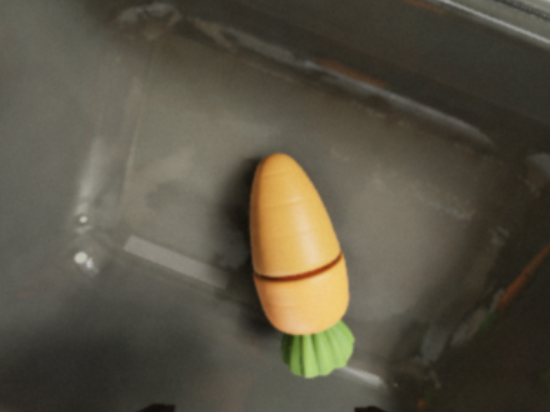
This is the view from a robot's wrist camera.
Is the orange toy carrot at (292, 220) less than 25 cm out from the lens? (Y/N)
Y
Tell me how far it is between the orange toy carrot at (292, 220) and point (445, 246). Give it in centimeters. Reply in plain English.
distance from the orange toy carrot at (292, 220) to point (445, 246) is roughly 7.8 cm
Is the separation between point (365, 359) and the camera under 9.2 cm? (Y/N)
N
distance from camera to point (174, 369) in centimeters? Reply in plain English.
Along the camera's viewing axis, point (174, 369) is 14.8 cm out.
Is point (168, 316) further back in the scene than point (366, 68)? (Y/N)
Y
